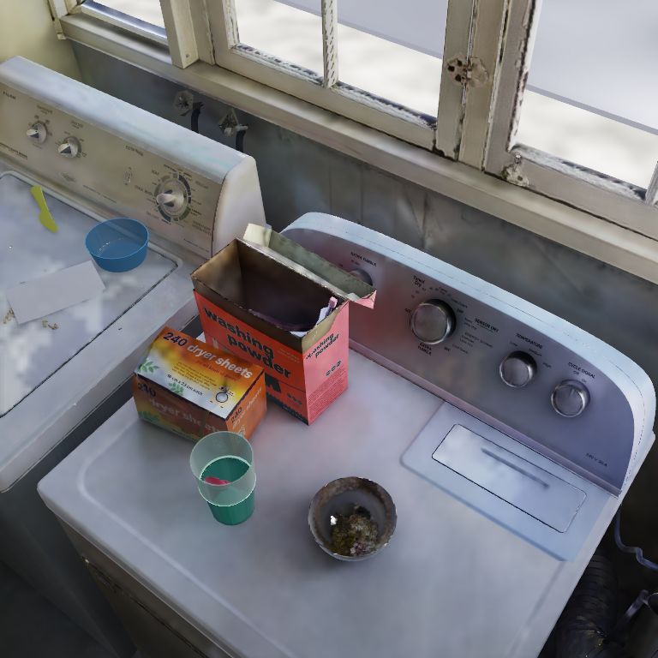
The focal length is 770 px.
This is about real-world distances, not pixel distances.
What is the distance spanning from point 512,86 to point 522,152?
0.123 metres

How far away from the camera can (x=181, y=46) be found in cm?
158.3

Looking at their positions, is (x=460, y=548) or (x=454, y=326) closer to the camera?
(x=460, y=548)

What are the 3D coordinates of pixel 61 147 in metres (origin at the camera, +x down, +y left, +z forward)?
(-0.367, 0.542, 1.555)

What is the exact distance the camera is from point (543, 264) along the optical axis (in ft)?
4.577

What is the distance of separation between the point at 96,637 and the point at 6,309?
0.894m

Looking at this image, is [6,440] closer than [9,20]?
Yes

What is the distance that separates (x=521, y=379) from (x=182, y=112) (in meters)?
0.943

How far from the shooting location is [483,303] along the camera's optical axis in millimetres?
1180

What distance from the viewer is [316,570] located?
1.082 metres

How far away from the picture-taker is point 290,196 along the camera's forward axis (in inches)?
67.69

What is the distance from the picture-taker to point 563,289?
4.611 ft

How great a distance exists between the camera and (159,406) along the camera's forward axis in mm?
1181

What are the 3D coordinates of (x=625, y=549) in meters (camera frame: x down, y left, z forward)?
(0.325, -0.436, 1.132)

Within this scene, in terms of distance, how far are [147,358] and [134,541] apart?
26.6 cm

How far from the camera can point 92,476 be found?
46.72 inches

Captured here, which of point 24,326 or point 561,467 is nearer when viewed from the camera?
point 561,467

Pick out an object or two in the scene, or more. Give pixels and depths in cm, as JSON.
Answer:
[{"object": "dryer lint trap cover", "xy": [479, 465], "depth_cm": 118.0}, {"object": "white sheet", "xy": [26, 301], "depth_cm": 142.3}, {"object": "green cup", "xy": [237, 463], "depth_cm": 112.4}, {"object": "dryer door", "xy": [139, 621], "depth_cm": 135.3}, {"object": "bowl", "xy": [347, 502], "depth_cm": 113.0}]
